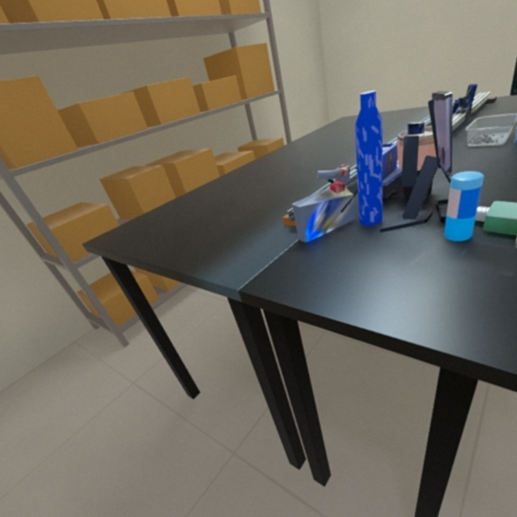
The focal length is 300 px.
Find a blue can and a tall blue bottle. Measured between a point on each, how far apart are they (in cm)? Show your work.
Blue can: pixel (457, 208), depth ~ 45.4 cm
Tall blue bottle: pixel (369, 140), depth ~ 49.6 cm
Gap across the image ~ 17.2 cm
Depth gap = 49.6 - 45.4 = 4.2 cm
Straight-line distance = sqrt(gap across the image**2 + depth gap**2) = sqrt(17.2**2 + 4.2**2) = 17.7 cm
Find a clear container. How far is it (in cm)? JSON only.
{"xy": [484, 131], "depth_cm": 80.8}
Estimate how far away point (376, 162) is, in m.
0.518
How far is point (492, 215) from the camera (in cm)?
47.2
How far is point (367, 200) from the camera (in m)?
0.557
